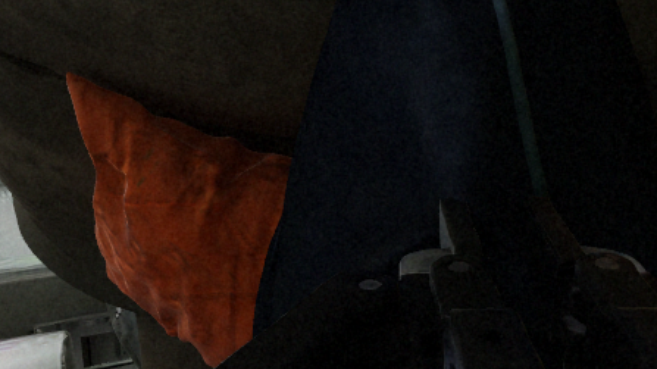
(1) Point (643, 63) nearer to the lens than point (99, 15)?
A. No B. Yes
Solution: B
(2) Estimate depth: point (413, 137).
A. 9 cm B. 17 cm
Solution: B
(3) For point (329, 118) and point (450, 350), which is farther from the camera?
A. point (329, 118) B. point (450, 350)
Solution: A
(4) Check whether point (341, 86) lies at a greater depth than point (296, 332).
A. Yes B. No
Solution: A
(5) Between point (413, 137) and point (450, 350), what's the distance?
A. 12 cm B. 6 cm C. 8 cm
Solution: C
